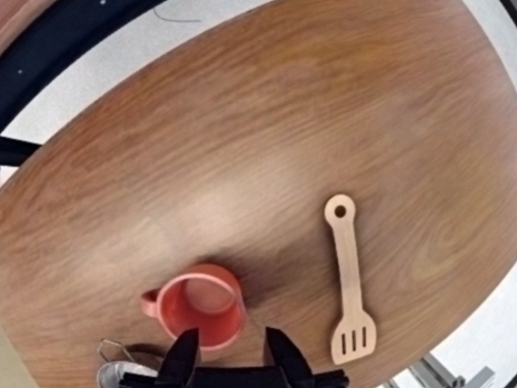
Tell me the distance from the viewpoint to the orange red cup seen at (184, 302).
180mm
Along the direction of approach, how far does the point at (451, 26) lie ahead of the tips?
37mm
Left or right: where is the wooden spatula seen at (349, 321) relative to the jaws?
right
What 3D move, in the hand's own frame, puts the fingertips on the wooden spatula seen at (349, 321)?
right: 97mm, down: 20mm, forward: 47mm
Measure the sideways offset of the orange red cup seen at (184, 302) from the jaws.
left: 37mm
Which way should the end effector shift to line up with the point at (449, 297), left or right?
right
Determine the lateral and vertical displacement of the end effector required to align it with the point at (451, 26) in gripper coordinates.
right: 257mm, up: 271mm
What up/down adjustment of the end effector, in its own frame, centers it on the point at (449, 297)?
down: 24mm
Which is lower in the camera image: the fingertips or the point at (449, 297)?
the fingertips
